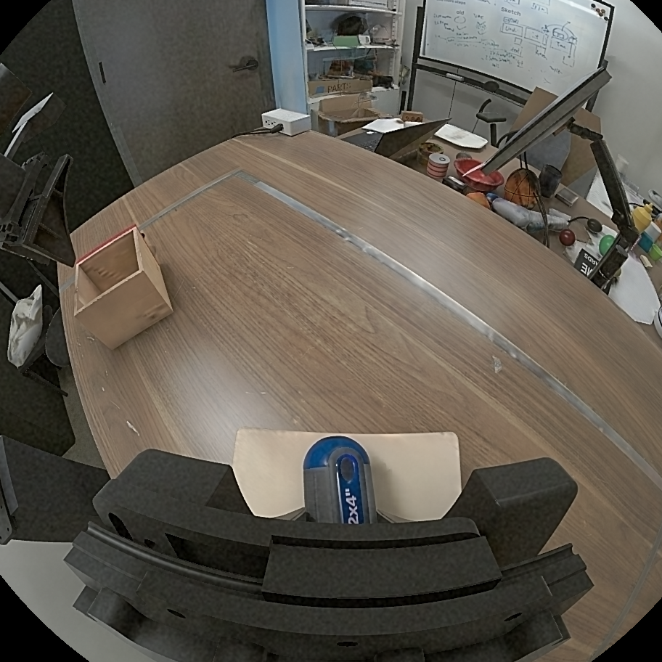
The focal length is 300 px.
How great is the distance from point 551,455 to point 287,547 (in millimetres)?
364

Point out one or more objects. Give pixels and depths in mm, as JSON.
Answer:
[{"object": "drawer", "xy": [129, 291], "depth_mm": 302}, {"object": "white slab", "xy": [454, 137], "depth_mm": 950}, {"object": "white box", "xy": [286, 117], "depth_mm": 636}]

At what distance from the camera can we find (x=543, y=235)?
639 millimetres

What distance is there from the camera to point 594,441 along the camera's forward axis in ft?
0.829

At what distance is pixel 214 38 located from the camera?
0.927 m

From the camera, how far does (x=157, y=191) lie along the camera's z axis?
55.1 centimetres

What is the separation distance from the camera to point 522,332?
34.0 centimetres

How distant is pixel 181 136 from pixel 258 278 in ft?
5.304

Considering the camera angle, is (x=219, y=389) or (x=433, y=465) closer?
(x=433, y=465)

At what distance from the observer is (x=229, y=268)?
1.343 ft

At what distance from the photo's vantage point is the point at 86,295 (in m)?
0.313

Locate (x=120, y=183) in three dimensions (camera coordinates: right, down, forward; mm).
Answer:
(-1283, -863, 1299)

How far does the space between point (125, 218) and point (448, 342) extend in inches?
26.45

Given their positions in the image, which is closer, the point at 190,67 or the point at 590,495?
the point at 590,495

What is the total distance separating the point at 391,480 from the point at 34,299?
147.9 centimetres

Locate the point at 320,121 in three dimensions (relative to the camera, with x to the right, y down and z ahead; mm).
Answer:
(-75, -1280, 1491)

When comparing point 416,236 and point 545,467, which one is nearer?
point 545,467

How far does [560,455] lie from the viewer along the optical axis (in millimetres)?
253
